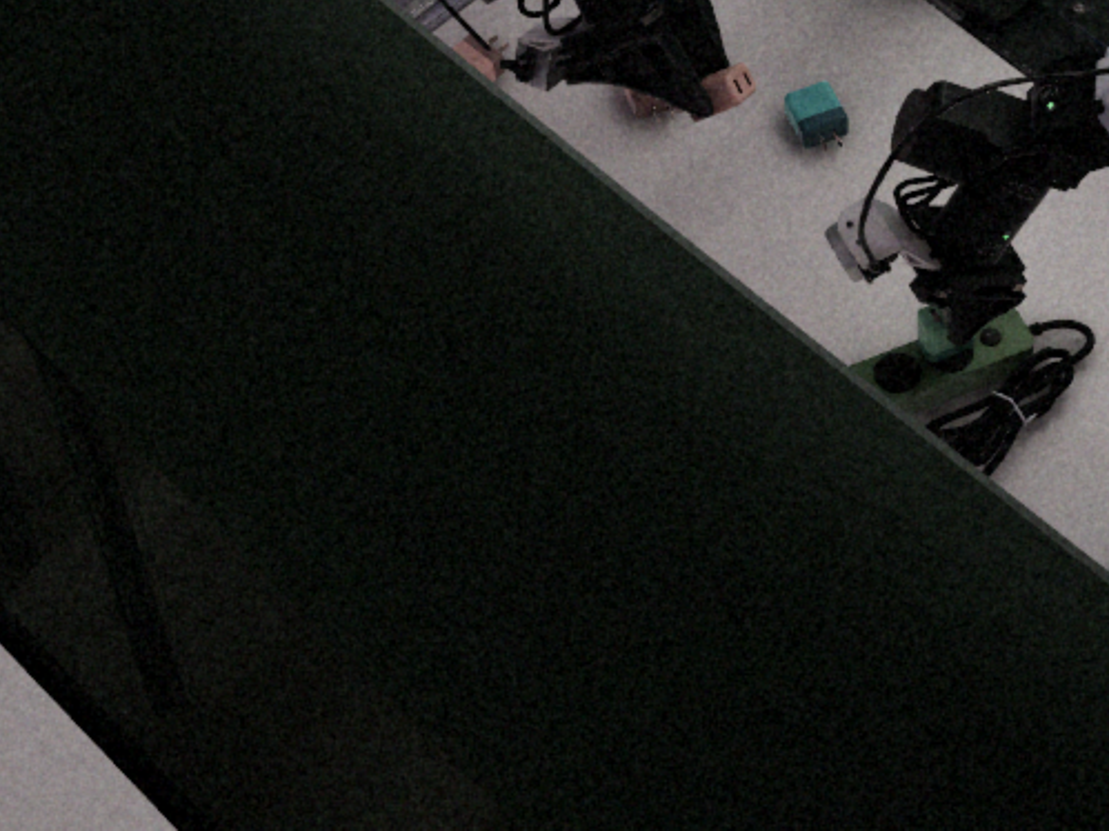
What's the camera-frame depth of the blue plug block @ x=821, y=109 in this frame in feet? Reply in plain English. Estimated at 9.8 feet.
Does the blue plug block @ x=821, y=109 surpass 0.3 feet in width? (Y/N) N
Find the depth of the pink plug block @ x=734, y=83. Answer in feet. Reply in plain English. Roughly 9.2 feet.
